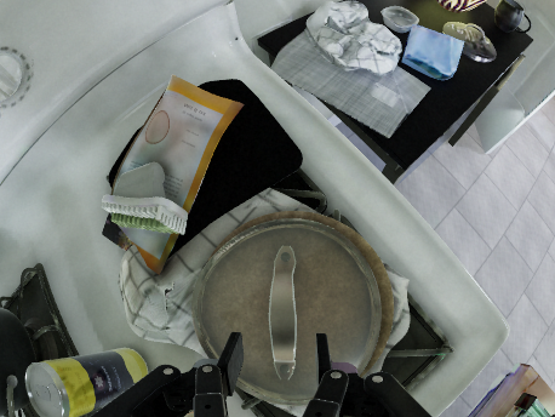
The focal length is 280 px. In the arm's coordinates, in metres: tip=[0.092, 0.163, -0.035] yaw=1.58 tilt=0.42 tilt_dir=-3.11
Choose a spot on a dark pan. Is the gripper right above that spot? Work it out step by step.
Dark pan: at (16, 336)
Where the gripper would land: (282, 338)
Error right in the picture ~ -0.353 m
Error up in the picture ~ -0.066 m
Picture right, in the arm's axes = (cos(yaw), sin(yaw)) = (cos(1.58), sin(1.58)) = (-0.009, 1.000)
Picture up, in the arm's axes = (-sin(yaw), cos(yaw)) = (-1.000, -0.009)
Move = error right * picture right + error up * picture up = -0.353 * (-0.009, 1.000) + (-0.066) * (-1.000, -0.009) = (0.069, -0.352) m
Goal = tip + move = (0.092, 0.163) + (0.069, -0.352) = (0.161, -0.189) m
Distance to move = sqrt(0.069**2 + (-0.352)**2) = 0.359 m
Lined up (within 0.02 m)? 0.359 >= 0.02, so no
